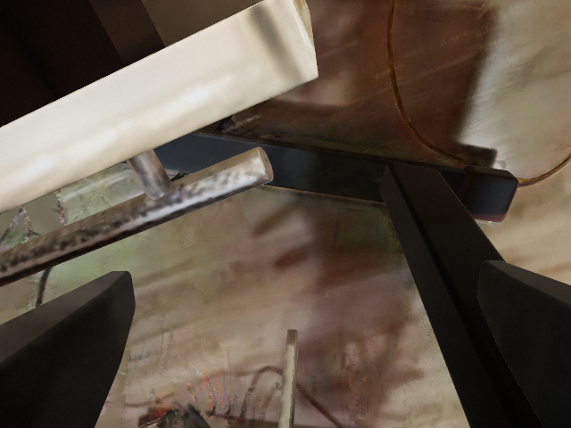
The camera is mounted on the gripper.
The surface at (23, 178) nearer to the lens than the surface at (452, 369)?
Yep
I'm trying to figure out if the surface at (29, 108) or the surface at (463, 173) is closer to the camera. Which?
The surface at (29, 108)
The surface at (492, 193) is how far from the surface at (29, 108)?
655 millimeters
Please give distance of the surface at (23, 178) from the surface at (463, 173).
730 millimeters
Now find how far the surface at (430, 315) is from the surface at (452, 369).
74 millimeters
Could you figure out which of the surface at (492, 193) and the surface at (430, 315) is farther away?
The surface at (492, 193)
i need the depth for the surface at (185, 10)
148 millimeters
